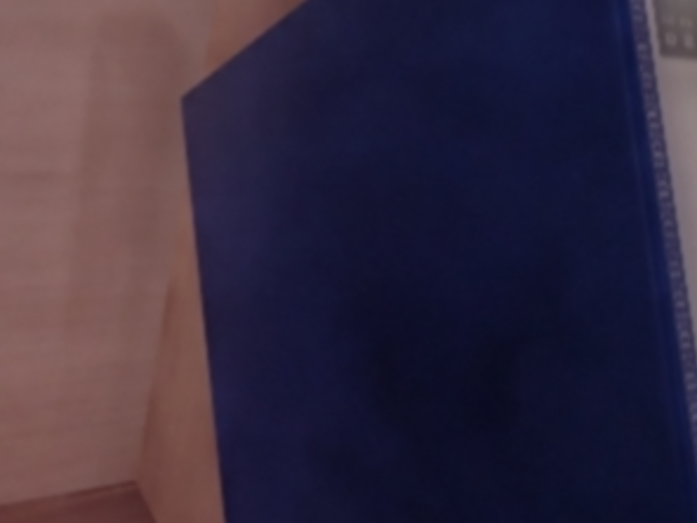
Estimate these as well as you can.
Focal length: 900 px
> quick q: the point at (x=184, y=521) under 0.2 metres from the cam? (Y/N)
N
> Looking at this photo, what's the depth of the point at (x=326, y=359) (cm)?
Roughly 30.0 centimetres from the viewpoint.
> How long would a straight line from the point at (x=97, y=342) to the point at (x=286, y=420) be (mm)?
approx 227 millimetres
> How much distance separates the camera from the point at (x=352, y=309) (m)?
0.285 metres, roughly.
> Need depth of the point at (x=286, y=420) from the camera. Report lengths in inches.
About 12.8 inches.
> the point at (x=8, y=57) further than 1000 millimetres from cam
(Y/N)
N
